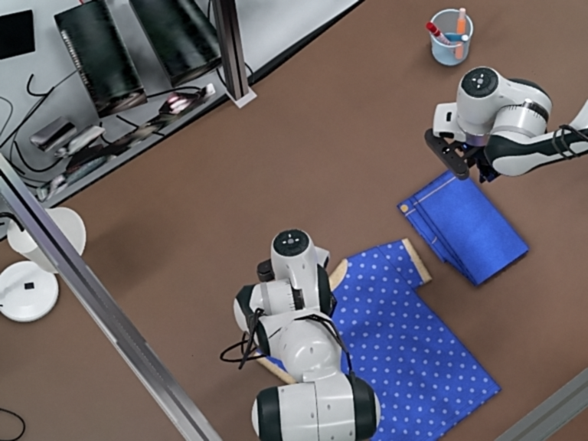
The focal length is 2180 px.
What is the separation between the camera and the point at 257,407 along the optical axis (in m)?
3.723

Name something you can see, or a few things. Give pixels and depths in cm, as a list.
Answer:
- blue trousers [459,235]: 457.6 cm

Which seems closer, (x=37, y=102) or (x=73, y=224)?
(x=73, y=224)

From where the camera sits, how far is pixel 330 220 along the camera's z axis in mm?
4624

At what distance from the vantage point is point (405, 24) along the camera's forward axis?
4809mm

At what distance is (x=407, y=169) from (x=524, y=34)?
41.7 cm

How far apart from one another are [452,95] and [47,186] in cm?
89.6

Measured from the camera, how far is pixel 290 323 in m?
3.843

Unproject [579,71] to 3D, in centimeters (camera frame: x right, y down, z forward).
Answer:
(62.1, -32.4, 474.0)

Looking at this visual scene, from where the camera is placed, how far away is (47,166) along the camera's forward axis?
4.712m

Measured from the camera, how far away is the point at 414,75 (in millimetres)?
4756

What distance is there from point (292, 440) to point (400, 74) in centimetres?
127.2

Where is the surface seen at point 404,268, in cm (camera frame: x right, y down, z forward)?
(23.2, 10.0, 456.6)

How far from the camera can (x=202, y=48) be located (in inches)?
187.18

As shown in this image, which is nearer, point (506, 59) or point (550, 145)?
point (550, 145)

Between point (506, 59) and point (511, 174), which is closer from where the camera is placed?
point (511, 174)

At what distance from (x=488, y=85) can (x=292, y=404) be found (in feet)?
2.555

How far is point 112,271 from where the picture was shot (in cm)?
460.2
